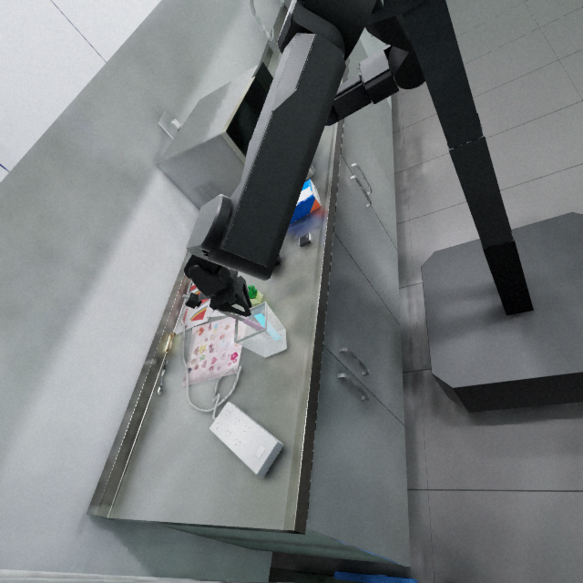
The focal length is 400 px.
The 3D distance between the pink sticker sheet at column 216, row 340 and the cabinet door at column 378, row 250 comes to 0.8 meters.
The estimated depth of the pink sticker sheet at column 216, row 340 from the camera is 1.2 meters.
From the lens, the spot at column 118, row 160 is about 1.4 meters away.
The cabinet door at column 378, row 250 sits 1.7 meters from the camera.
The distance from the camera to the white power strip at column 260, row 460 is 0.8 meters.
